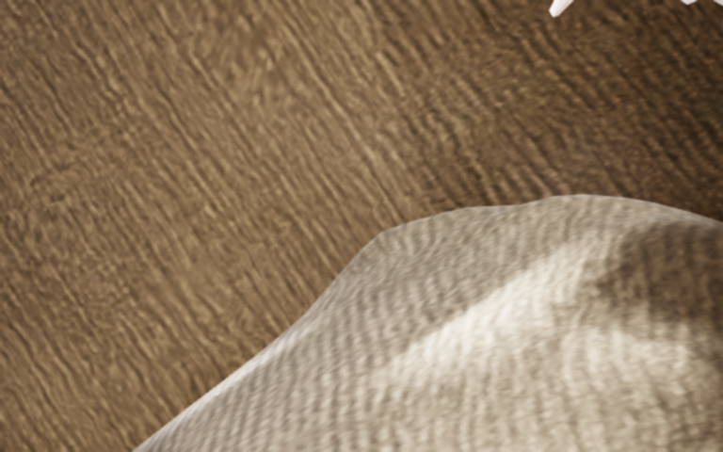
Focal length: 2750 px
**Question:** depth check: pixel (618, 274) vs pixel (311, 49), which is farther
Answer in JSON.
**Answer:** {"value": "pixel (311, 49)"}

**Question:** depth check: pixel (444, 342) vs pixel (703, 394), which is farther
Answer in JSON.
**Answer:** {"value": "pixel (444, 342)"}

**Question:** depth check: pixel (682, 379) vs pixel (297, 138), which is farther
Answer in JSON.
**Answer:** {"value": "pixel (297, 138)"}

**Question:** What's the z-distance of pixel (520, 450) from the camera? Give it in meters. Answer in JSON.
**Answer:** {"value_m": 0.376}

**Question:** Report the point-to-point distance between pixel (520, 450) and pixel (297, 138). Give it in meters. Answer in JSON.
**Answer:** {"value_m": 0.322}

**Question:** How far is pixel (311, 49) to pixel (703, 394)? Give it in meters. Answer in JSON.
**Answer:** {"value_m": 0.334}

